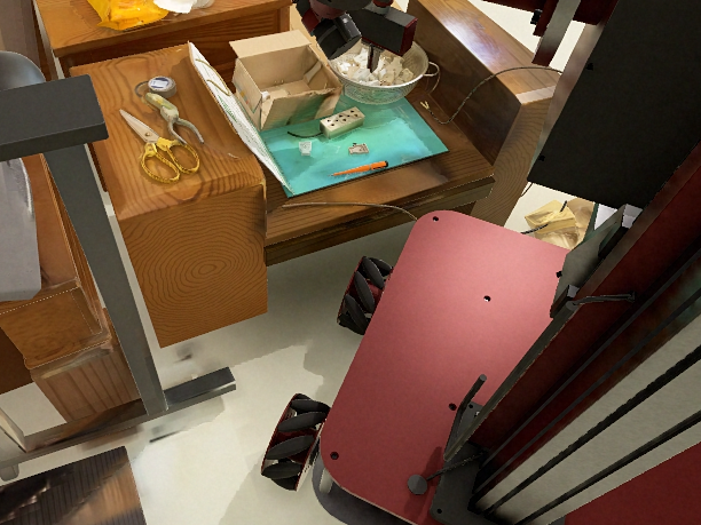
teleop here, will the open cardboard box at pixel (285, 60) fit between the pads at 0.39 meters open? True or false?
True.
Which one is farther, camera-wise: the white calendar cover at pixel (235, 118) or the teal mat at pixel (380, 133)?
teal mat
